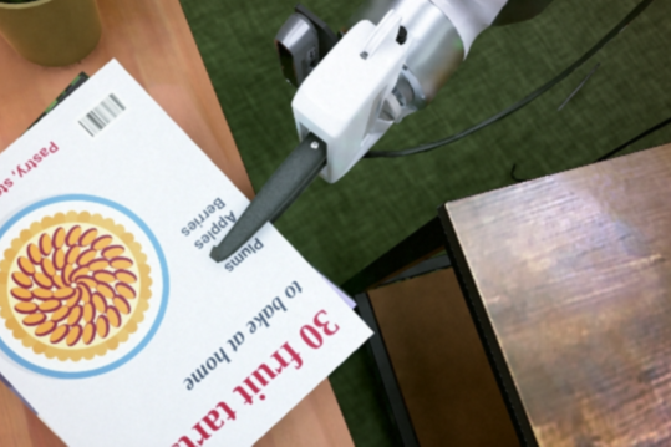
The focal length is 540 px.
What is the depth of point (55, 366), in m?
0.383
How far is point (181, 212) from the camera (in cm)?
39.2
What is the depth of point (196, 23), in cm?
104.7
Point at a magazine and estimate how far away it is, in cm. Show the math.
Location: (106, 328)
Endpoints: (1, 153), (263, 434)
Span in pixels = sqrt((263 - 1)^2 + (434 - 153)^2) = 384 px
Real span: about 28.0 cm
Distance = focal length * real span / span in pixels = 540 * 28.0 / 384 = 39.4 cm
